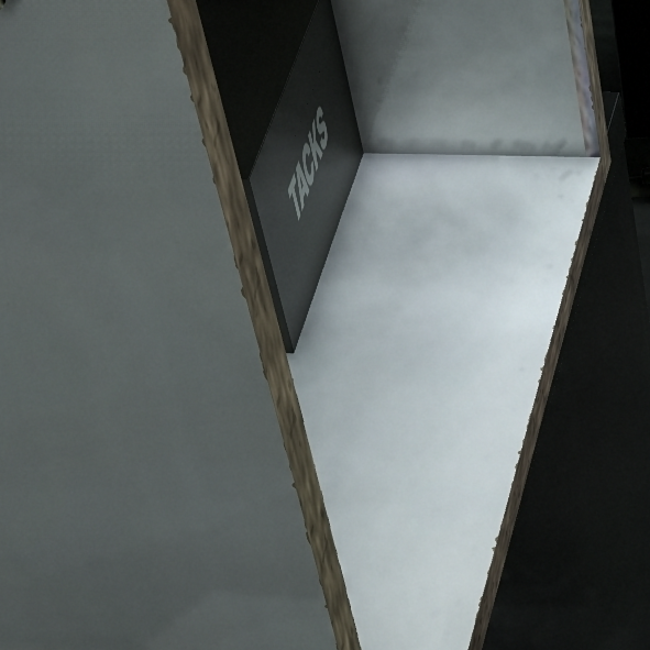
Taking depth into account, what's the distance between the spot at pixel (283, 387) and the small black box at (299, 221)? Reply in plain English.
Straight-line distance, the spot at pixel (283, 387) to the small black box at (299, 221): 280 millimetres.
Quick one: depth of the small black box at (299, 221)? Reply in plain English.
Looking through the camera, the small black box at (299, 221) is about 845 millimetres away.
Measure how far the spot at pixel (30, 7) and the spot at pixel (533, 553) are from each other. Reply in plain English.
Taking depth into account, the spot at pixel (30, 7) and the spot at pixel (533, 553) are 393 millimetres apart.
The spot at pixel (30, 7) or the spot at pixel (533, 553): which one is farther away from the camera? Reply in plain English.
Of the spot at pixel (30, 7) and the spot at pixel (533, 553), the one sitting further away is the spot at pixel (533, 553).
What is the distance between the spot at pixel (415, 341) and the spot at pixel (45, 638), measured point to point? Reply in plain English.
The straight-line distance between the spot at pixel (415, 341) and the spot at pixel (45, 638) is 229 millimetres.
